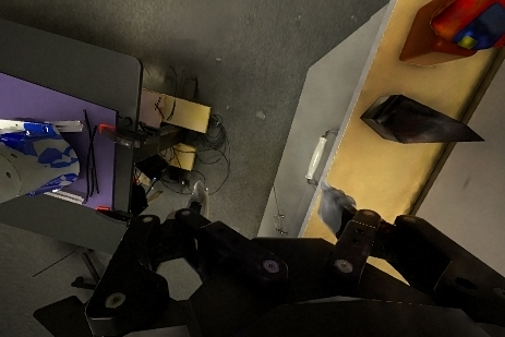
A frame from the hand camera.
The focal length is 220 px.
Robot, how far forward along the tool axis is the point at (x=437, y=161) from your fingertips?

22.7 centimeters.

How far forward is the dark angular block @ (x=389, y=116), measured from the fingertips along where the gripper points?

18.2 centimeters.

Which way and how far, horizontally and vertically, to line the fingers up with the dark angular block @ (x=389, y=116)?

Right: 22.0 centimeters, up: 4.2 centimeters.

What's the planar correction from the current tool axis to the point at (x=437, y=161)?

Right: 37.0 centimeters, down: 4.3 centimeters.

